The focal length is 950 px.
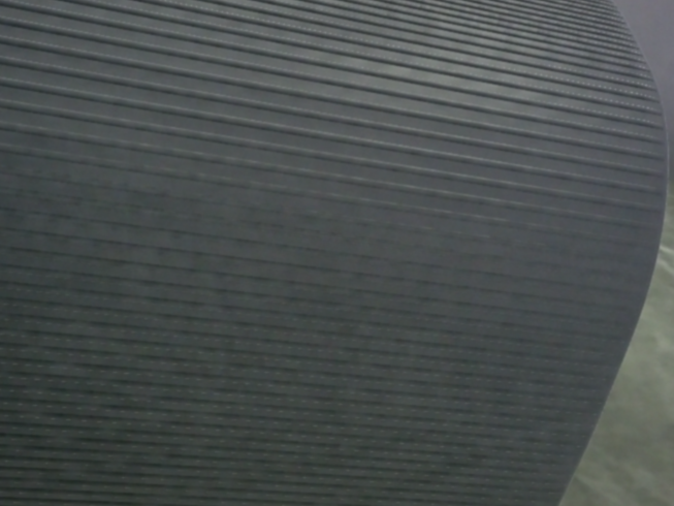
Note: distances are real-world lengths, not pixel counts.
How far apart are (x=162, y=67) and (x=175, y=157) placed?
24 millimetres

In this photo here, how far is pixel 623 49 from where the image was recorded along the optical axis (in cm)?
29.5

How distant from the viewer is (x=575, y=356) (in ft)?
0.92

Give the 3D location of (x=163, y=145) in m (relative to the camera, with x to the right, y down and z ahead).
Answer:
(-0.045, -0.028, 0.247)

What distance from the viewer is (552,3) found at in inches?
12.38

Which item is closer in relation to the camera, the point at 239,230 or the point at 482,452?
the point at 239,230

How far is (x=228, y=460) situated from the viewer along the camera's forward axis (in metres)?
0.30

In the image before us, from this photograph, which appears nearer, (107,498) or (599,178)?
(599,178)

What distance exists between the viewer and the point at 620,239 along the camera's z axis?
265 millimetres

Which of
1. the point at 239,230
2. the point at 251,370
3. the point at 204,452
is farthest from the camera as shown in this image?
the point at 204,452

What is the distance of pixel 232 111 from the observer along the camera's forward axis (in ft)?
0.82

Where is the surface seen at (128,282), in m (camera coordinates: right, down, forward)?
(-0.056, 0.008, 0.256)

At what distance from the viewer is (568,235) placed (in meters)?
0.26

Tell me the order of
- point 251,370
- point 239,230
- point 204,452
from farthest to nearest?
point 204,452, point 251,370, point 239,230

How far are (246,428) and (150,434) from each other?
0.03 metres

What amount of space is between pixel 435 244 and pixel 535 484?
10.1cm

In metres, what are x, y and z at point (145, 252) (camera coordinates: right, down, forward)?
(-0.051, 0.000, 0.252)

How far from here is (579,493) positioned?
0.42m

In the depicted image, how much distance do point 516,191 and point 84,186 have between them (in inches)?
4.56

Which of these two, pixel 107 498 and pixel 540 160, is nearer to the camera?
pixel 540 160

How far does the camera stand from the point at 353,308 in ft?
0.87

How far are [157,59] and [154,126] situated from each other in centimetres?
1.9
